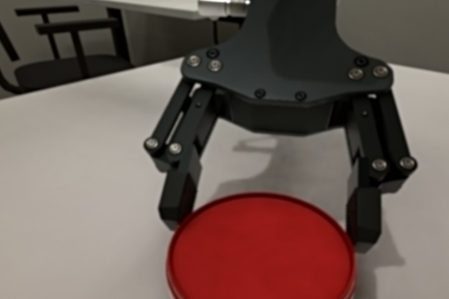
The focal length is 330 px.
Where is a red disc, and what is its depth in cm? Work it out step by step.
Position in the image: (233, 297)
Edge pixels: (166, 274), (357, 274)
Apparent span = 357 - 166 = 191 px
Actual span: about 5.9 cm
Distance = focal length * actual span / apparent span = 330 * 5.9 / 191 = 10.2 cm
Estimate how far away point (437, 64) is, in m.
1.280
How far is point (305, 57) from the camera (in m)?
0.142
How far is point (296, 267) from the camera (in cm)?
10.6
